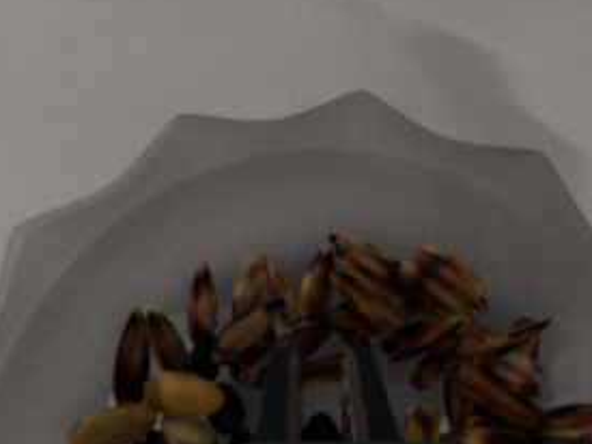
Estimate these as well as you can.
### Estimate the real-world distance between the surface at column 52, row 63 and the surface at column 360, row 78. Report lengths in cm. Number only.
11.1

### Depth estimate for the surface at column 414, row 427, please. Report lengths in cm. Number only.
17.4

### Is the camera more than 10 cm away from the surface at column 349, row 1? (Y/N)
Y

### Depth of the surface at column 401, row 100 from the viewer? Report lengths in cm. Number only.
22.0

### Need to know how much deeper the surface at column 52, row 63 is than the surface at column 132, row 378. Report lengths in cm. Number only.
5.0

### Quick one: depth of the surface at column 313, row 16? Report lengths in cm. Number only.
23.0

### What's the range from the camera to the surface at column 360, row 78? Report lengths in cm. Number only.
22.3

